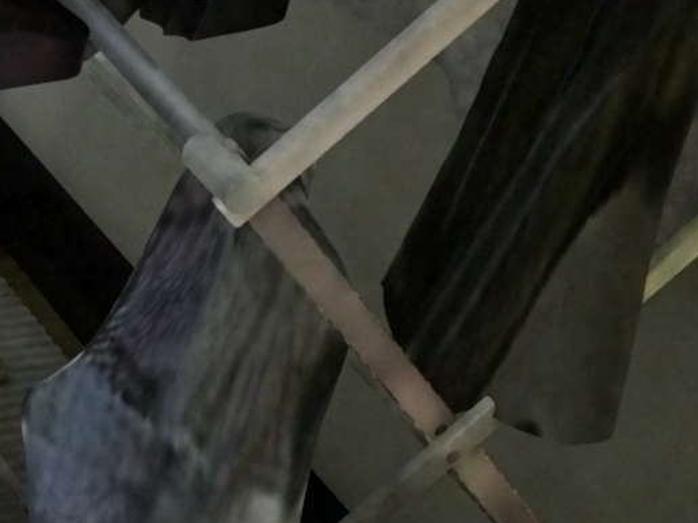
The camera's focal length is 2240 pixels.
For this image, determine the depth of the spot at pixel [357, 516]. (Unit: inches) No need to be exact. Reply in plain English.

It's 45 in away.

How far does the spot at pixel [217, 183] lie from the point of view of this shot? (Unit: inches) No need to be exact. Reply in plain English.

Maybe 38 in.

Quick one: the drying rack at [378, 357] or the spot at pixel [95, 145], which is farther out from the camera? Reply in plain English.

I think the spot at pixel [95, 145].

